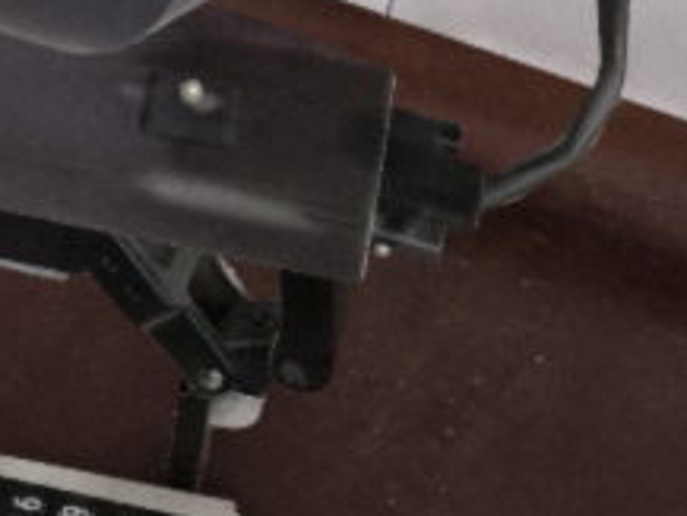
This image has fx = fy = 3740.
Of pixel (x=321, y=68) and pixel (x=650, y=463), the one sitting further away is pixel (x=650, y=463).
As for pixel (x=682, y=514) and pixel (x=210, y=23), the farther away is pixel (x=682, y=514).
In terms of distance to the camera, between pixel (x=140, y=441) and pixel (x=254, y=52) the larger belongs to pixel (x=140, y=441).
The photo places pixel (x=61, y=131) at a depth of 68.9 cm.
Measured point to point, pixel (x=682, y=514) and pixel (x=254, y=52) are 22.8 cm apart.
